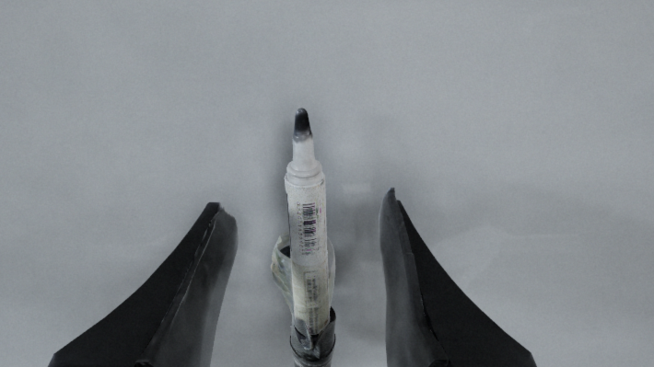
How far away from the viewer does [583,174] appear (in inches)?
6.15

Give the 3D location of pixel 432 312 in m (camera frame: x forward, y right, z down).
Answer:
(0.095, 0.026, 0.032)

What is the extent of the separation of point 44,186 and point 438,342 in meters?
0.16

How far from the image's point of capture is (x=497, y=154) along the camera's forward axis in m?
0.15

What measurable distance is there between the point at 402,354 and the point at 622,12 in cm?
12.5

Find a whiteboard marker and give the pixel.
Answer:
(313, 261)

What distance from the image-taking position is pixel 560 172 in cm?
15.6

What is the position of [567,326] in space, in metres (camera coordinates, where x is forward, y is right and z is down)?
(0.212, 0.130, 0.077)

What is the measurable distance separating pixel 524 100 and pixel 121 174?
156 millimetres

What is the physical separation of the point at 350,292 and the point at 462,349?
11.4 centimetres

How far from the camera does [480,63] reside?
13.1cm

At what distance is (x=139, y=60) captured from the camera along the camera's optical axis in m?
0.13

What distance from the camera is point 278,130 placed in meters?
0.14

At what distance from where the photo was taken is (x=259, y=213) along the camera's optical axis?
16.7 centimetres

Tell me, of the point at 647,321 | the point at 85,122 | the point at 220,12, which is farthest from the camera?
the point at 647,321

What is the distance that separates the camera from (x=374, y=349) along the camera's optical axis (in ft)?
0.73

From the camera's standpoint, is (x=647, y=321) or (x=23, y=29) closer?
(x=23, y=29)

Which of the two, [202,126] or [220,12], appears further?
[202,126]
